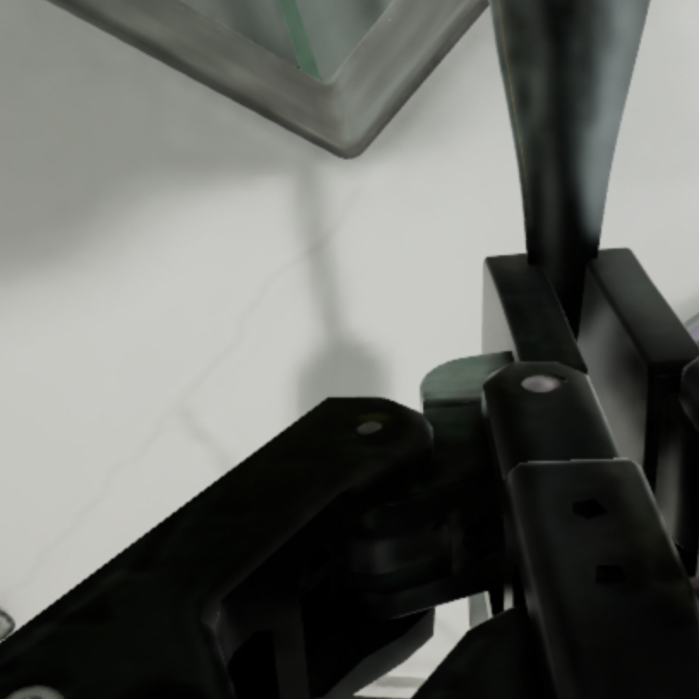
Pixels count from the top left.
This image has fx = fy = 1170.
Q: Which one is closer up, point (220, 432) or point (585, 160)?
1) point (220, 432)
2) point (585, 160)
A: 2) point (585, 160)
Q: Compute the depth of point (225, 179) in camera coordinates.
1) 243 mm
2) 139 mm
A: 1) 243 mm
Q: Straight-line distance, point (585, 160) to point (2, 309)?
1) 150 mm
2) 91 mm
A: 1) 150 mm
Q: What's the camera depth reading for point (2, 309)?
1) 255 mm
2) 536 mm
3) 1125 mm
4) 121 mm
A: 1) 255 mm
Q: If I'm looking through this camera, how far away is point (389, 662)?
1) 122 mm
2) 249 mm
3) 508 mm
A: 1) 122 mm
